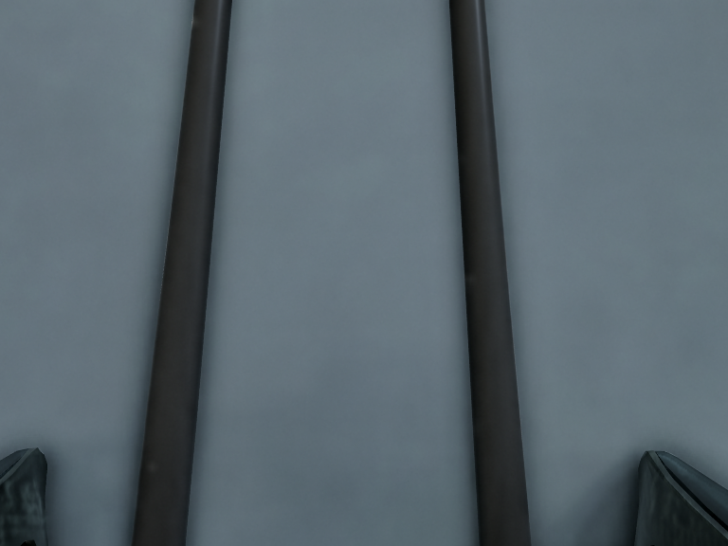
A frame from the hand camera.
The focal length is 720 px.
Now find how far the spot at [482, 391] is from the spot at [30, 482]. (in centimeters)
6.1cm
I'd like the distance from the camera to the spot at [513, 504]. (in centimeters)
9.6cm
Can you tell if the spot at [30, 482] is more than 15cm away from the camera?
no
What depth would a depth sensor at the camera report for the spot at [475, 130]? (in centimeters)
10.7cm
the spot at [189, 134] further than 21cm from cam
no
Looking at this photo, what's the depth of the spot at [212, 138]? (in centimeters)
10.7cm
